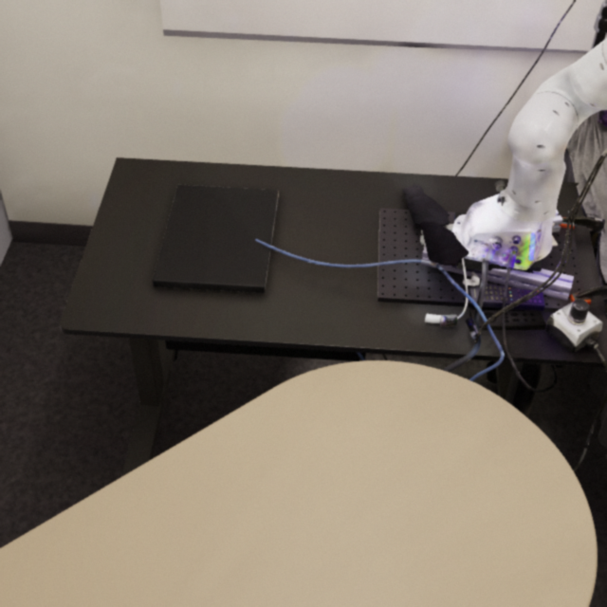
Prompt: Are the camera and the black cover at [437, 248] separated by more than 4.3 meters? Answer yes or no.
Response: No

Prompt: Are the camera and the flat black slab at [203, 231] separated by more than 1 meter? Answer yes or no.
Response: Yes

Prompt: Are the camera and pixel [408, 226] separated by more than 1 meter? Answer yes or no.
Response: Yes

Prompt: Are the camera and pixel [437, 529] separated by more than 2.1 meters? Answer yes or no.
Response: No

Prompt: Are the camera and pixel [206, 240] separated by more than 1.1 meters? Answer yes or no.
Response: Yes

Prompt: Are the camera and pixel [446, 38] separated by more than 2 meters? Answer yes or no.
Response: Yes

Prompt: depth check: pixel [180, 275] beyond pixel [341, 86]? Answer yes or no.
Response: No

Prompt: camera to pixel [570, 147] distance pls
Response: Around 2.49 meters

